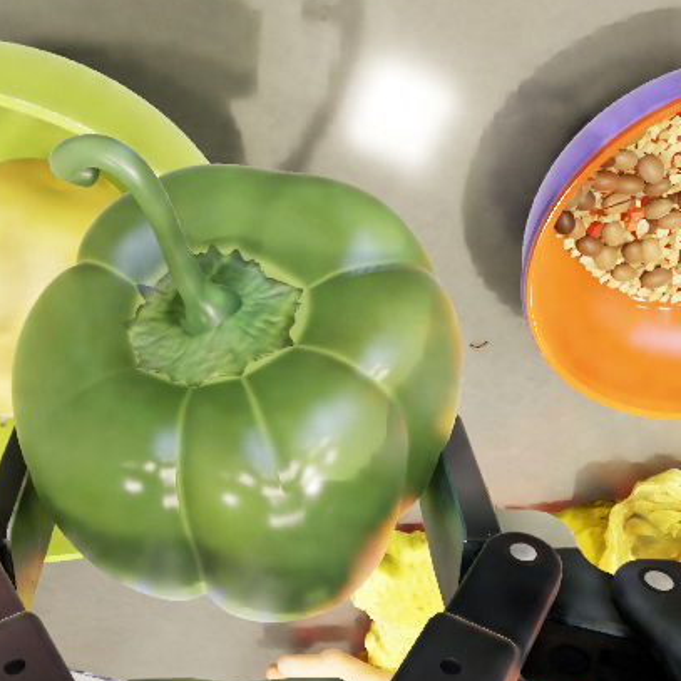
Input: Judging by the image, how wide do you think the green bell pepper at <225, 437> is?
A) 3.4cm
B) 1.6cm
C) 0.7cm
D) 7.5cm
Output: D
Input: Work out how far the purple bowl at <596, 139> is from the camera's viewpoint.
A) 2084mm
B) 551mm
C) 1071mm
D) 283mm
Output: D
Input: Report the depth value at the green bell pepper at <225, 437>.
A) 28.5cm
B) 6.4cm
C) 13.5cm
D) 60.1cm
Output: C
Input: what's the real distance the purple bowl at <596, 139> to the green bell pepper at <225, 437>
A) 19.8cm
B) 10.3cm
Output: A
